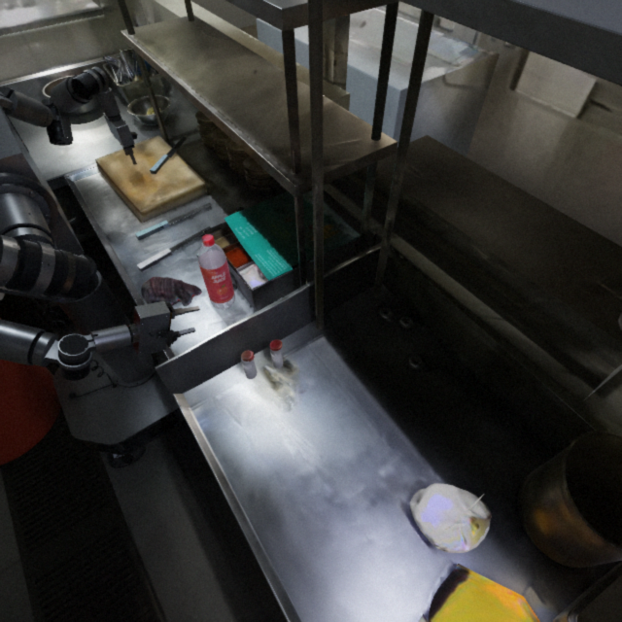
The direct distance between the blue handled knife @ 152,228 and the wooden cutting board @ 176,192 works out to 0.2 meters.
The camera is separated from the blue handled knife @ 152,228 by 1.5 meters.
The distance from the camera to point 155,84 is 2.1 meters.
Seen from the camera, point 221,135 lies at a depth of 1.7 meters.
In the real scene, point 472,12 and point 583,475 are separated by 1.0 meters, point to point.
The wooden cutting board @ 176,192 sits 1.6 meters from the camera.
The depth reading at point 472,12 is 0.4 meters.
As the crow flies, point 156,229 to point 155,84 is 1.1 meters.
